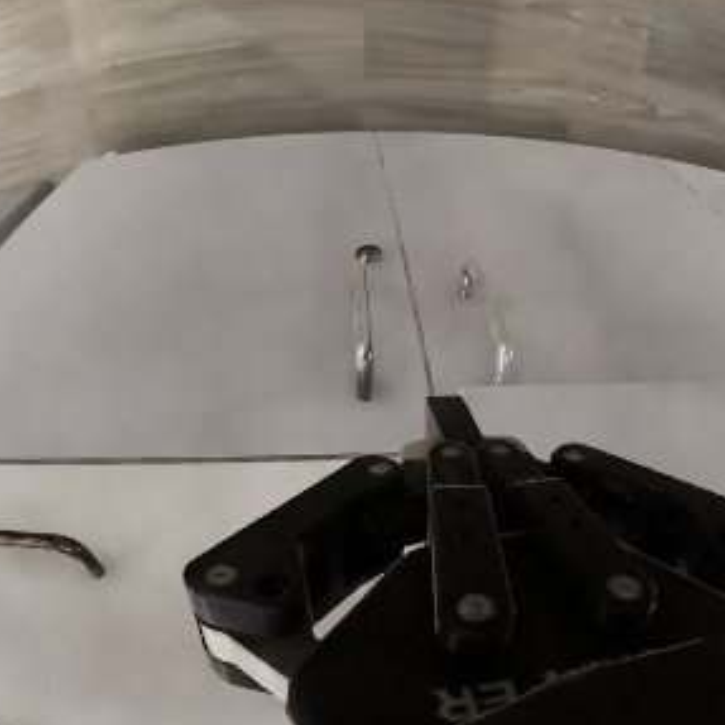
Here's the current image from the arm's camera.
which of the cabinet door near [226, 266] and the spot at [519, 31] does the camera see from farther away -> Depth comparison of the cabinet door near [226, 266] and the spot at [519, 31]: the farther is the spot at [519, 31].
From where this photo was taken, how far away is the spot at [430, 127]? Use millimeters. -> In camera coordinates, the spot at [430, 127] has a depth of 771 millimetres.
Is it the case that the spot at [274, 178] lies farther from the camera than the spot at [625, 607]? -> Yes
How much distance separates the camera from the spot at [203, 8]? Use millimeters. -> The distance between the lens and the spot at [203, 8] is 618 millimetres.
